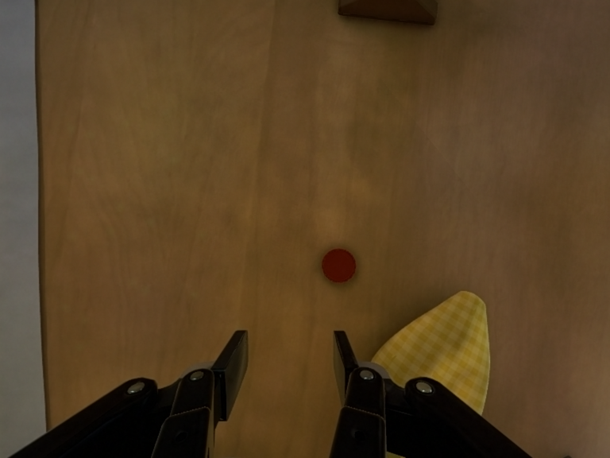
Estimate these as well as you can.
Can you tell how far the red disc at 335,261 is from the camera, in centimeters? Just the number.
20.2
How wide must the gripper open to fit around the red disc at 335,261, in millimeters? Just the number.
31
